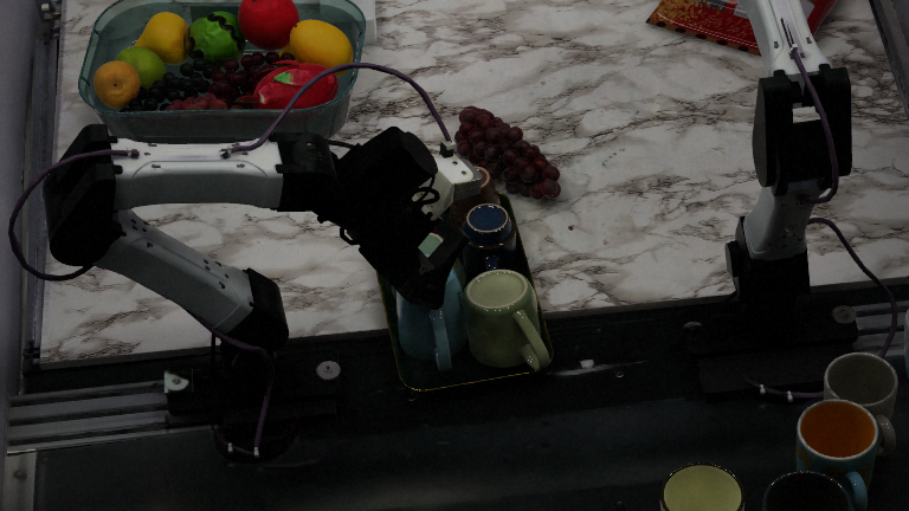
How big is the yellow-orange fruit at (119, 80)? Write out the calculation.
True size ≈ 6.0 cm
Edges: (100, 100), (133, 67)
Apparent size = √((133 - 100)² + (100 - 67)²) = 47 px
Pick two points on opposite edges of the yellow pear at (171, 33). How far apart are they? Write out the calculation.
True size ≈ 6.3 cm
Edges: (158, 56), (181, 17)
Apparent size = √((181 - 158)² + (56 - 17)²) = 45 px
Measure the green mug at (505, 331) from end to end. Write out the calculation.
True size ≈ 11.5 cm
Edges: (493, 269), (512, 366)
Apparent size = √((512 - 493)² + (366 - 269)²) = 99 px
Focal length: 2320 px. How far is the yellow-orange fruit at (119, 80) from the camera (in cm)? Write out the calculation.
Distance from the camera = focal length · true size / apparent size = 2320 · 6.0 / 47 = 296.2 cm
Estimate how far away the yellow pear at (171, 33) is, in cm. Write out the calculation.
Distance from the camera = focal length · true size / apparent size = 2320 · 6.3 / 45 = 324.8 cm
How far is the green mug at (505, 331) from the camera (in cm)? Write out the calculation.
Distance from the camera = focal length · true size / apparent size = 2320 · 11.5 / 99 = 269.5 cm
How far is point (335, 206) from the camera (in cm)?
248.3
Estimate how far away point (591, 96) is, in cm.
305.6
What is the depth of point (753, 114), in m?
3.013
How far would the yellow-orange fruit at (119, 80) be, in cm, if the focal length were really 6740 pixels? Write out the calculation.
Distance from the camera = focal length · true size / apparent size = 6740 · 6.0 / 47 = 860.4 cm
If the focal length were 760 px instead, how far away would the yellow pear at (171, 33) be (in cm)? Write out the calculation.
Distance from the camera = focal length · true size / apparent size = 760 · 6.3 / 45 = 106.4 cm
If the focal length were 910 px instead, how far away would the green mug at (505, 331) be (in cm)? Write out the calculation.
Distance from the camera = focal length · true size / apparent size = 910 · 11.5 / 99 = 105.7 cm
